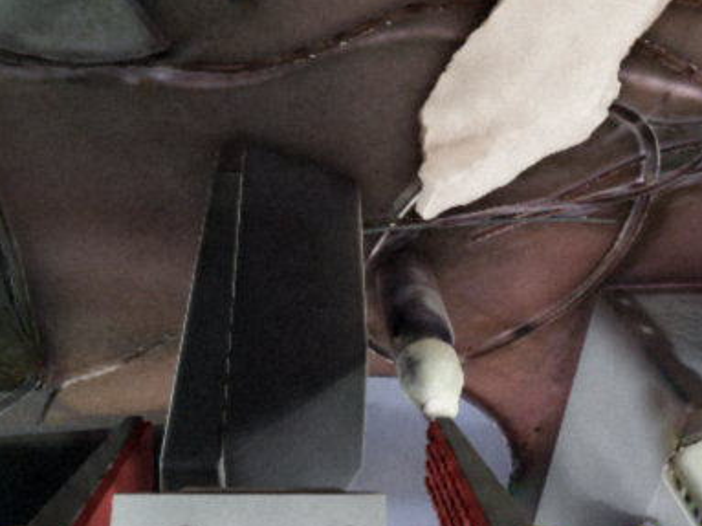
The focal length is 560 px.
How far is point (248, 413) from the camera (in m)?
0.14
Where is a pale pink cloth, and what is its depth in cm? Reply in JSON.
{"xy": [578, 2], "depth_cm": 24.2}
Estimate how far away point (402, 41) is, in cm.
27.7
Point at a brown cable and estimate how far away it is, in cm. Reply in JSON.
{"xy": [407, 11], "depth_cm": 26.5}
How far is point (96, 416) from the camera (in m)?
0.41
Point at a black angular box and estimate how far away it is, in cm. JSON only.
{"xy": [270, 367], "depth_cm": 15.9}
